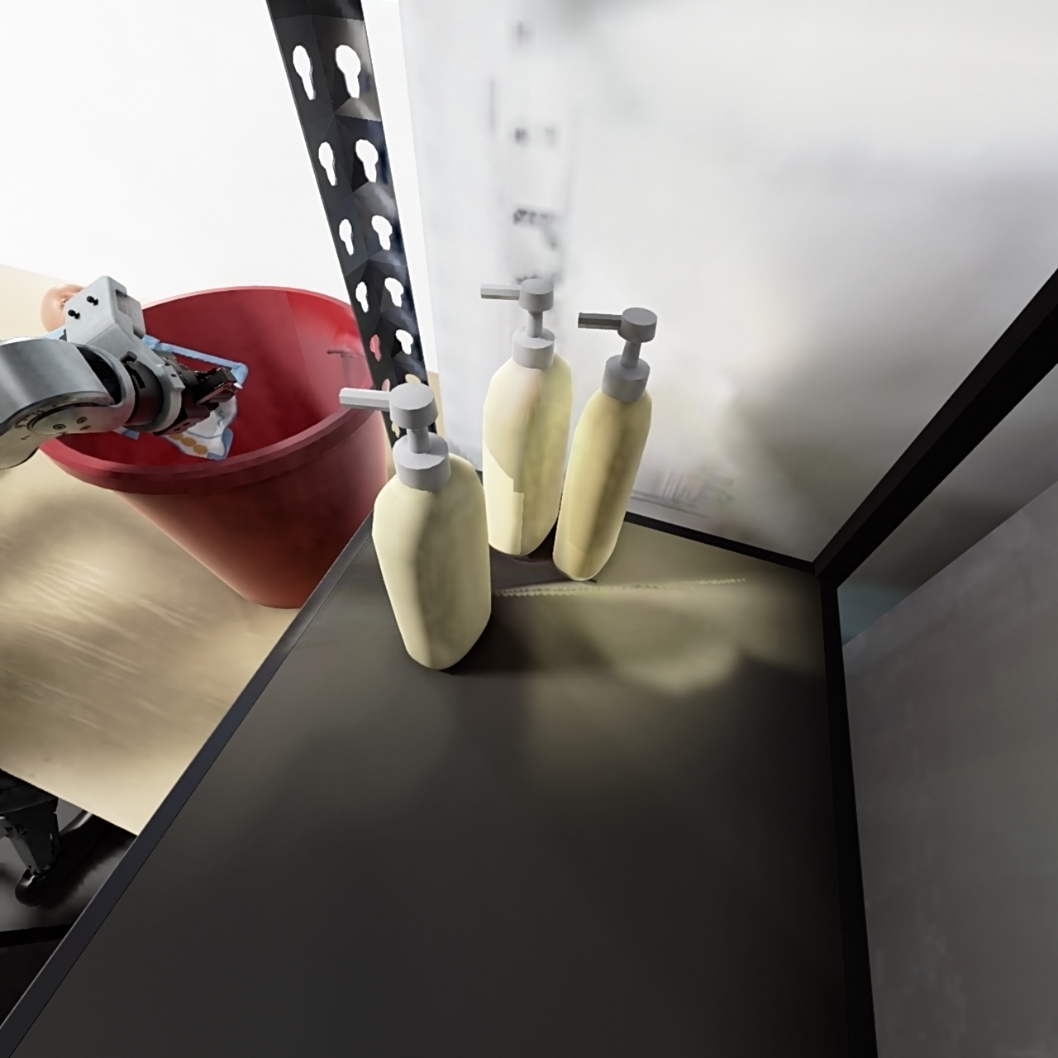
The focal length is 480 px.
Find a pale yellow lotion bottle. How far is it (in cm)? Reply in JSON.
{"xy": [530, 438], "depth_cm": 29.7}
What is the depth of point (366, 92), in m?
0.261
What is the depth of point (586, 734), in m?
0.316
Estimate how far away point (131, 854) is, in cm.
26.4
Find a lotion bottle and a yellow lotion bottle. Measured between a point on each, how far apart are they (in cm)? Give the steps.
Lotion bottle: pixel (444, 554), depth ≈ 23.8 cm
Yellow lotion bottle: pixel (604, 446), depth ≈ 27.7 cm
Gap in the image plane ≈ 10.4 cm
Depth gap = 27.7 - 23.8 = 3.9 cm
Distance = √(gap in the image plane² + depth gap²) = √(10.4² + 3.9²) = 11.1 cm
